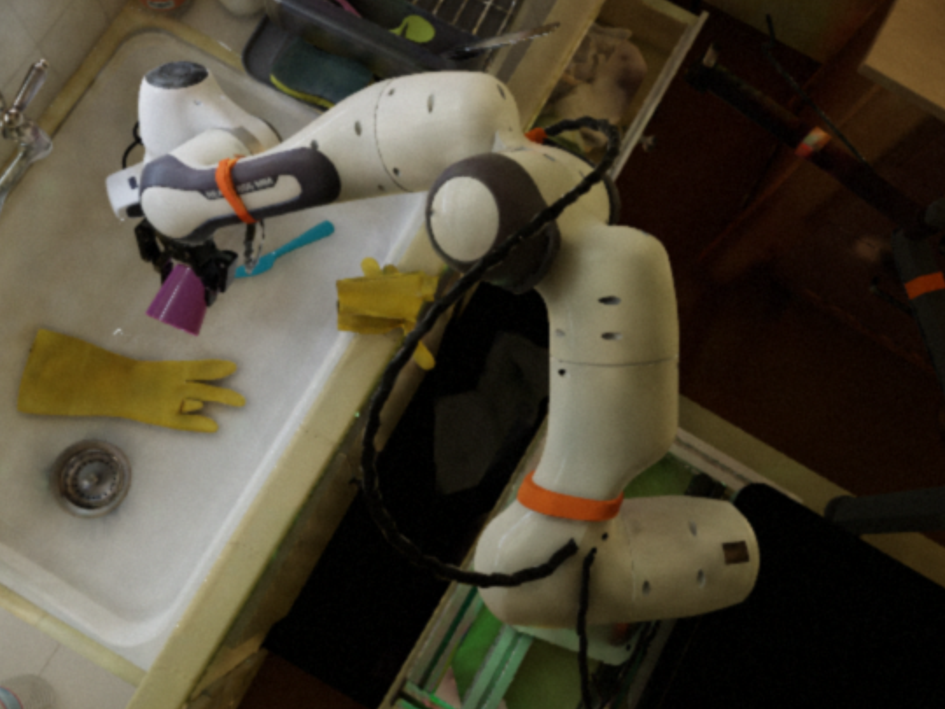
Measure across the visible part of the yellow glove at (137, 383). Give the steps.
Actual size ≈ 30.9 cm
Opposite edges: (24, 369), (243, 397)
Apparent size = √((243 - 24)² + (397 - 369)²) = 221 px
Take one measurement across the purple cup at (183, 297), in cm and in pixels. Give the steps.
Actual size ≈ 6.6 cm
Opposite edges: (161, 287), (206, 307)
Apparent size = √((206 - 161)² + (307 - 287)²) = 49 px
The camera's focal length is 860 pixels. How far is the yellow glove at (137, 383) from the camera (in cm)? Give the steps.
Distance = focal length · actual size / apparent size = 860 · 30.9 / 221 = 120.2 cm
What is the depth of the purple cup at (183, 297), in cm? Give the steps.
Distance = focal length · actual size / apparent size = 860 · 6.6 / 49 = 115.8 cm
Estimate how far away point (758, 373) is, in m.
2.10
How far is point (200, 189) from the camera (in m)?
0.87
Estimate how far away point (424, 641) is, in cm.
111.5
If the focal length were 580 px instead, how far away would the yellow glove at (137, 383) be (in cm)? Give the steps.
Distance = focal length · actual size / apparent size = 580 · 30.9 / 221 = 81.1 cm
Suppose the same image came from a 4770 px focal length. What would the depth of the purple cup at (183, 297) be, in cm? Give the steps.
Distance = focal length · actual size / apparent size = 4770 · 6.6 / 49 = 642.5 cm
